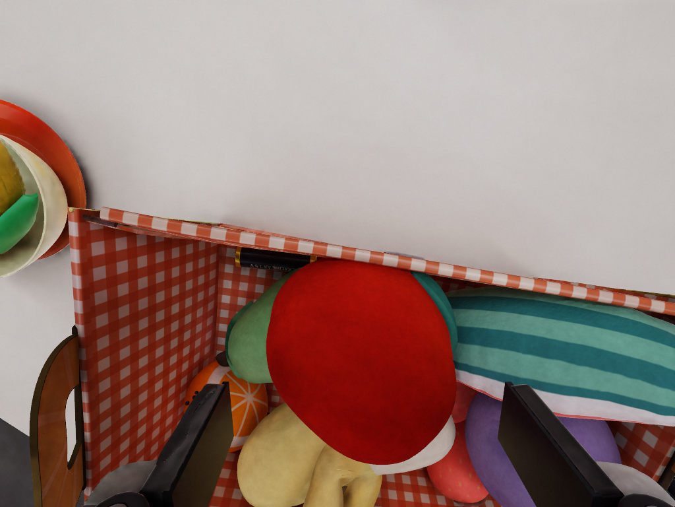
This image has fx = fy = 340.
<question>how far sideways is the spot at pixel (262, 363) from the tool tip
[a] right 5 centimeters
[b] left 5 centimeters</question>
<answer>[b] left 5 centimeters</answer>
<question>Would the jaws have to travel up or down in the wrist-cam image to be aimed directly at the spot at pixel (556, 288)?
[a] up
[b] down</question>
<answer>[a] up</answer>
<question>to point at the spot at pixel (86, 336) how must the gripper move in left right and up down
[a] right 11 centimeters / up 1 centimeter
[b] left 11 centimeters / up 1 centimeter</question>
<answer>[b] left 11 centimeters / up 1 centimeter</answer>
<question>How far to go forward till I'm level with the spot at pixel (556, 288)?</question>
<answer>2 centimeters</answer>
<question>How much do the fingers need to go left or right to get in line with the spot at pixel (556, 288)?
[a] right 7 centimeters
[b] left 7 centimeters</question>
<answer>[a] right 7 centimeters</answer>
